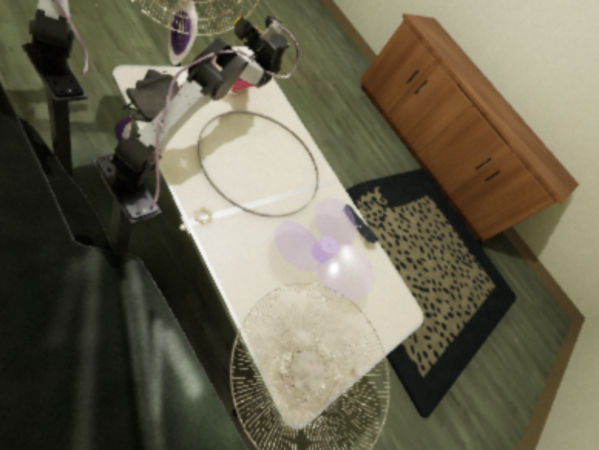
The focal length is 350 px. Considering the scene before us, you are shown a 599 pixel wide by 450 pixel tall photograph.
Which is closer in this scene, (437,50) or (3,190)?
(3,190)

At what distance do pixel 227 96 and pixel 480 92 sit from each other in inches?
72.92

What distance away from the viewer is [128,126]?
164.9 centimetres

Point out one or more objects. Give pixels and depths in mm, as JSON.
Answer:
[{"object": "lilac fan blade", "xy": [332, 265], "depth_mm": 1085}, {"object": "wire fan grille", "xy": [311, 375], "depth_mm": 913}]

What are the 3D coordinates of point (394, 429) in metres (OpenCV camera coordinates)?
(0.425, 0.899, 1.548)

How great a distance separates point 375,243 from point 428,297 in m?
0.92

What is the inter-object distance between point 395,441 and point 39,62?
1.88 metres

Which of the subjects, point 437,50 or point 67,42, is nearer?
point 67,42

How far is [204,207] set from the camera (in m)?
1.02

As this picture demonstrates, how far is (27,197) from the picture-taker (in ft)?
3.21

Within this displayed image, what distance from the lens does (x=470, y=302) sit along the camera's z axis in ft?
6.99

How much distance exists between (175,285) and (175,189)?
55.6 centimetres

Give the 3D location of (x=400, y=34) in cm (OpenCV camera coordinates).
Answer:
(73.3, -137.1, 240.3)

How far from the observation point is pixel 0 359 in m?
0.80

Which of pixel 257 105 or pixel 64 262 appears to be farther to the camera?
pixel 257 105

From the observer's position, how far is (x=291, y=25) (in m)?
2.83

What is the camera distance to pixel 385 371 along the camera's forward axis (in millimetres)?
1664

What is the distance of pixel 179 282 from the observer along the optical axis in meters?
1.44
